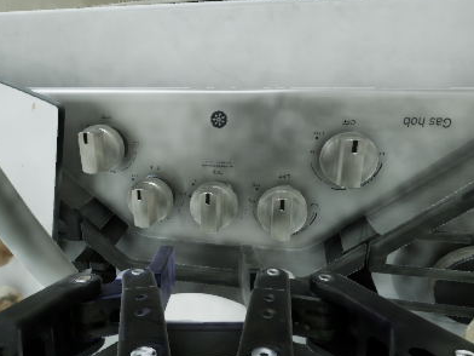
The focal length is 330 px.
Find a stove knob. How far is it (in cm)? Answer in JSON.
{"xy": [209, 205], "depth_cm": 28.2}
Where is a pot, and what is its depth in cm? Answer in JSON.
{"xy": [41, 248], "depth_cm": 18.7}
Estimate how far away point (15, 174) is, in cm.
30.9
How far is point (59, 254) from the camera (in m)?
0.194
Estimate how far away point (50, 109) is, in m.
0.276
